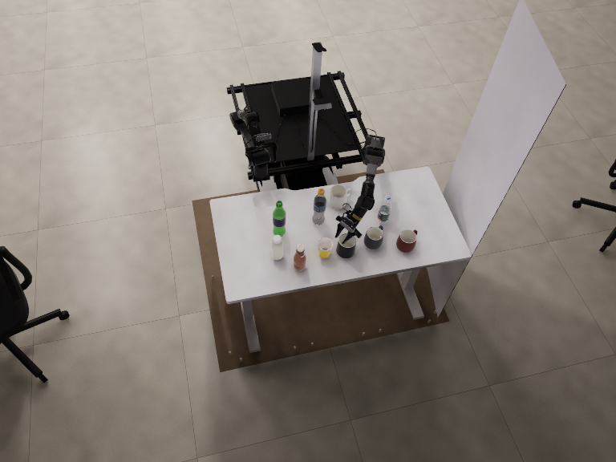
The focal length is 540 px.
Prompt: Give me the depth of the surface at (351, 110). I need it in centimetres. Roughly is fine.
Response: I'd say 419 cm.

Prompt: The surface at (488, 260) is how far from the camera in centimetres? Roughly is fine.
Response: Depth: 344 cm.

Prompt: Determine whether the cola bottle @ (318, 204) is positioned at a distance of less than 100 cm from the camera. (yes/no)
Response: no

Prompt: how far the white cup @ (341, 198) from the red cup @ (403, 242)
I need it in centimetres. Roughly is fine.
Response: Straight line: 38 cm.

